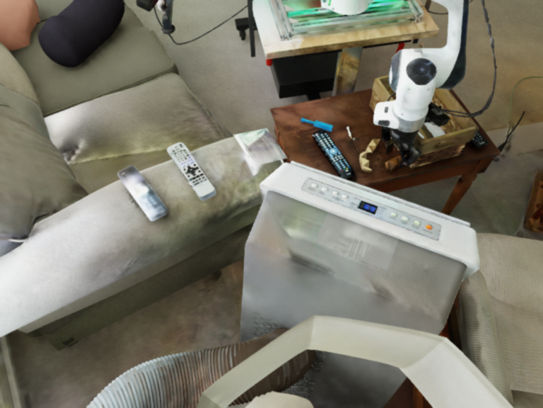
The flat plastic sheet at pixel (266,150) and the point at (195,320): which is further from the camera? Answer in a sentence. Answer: Between the point at (195,320) and the flat plastic sheet at pixel (266,150), the one that lies farther from the camera is the point at (195,320).
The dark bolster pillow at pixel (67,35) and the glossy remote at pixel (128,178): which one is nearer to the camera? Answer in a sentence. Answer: In the depth comparison of the dark bolster pillow at pixel (67,35) and the glossy remote at pixel (128,178), the closer one is the glossy remote.
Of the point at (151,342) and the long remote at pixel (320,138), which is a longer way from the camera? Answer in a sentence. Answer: Between the point at (151,342) and the long remote at pixel (320,138), the object deeper in the scene is the point at (151,342).
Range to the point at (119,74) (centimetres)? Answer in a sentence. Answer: The distance from the camera to the point at (119,74) is 171cm.
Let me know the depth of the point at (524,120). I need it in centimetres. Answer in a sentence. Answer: Looking through the camera, the point at (524,120) is about 216cm away.
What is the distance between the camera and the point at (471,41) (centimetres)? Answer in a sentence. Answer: The point at (471,41) appears at a camera distance of 252cm.
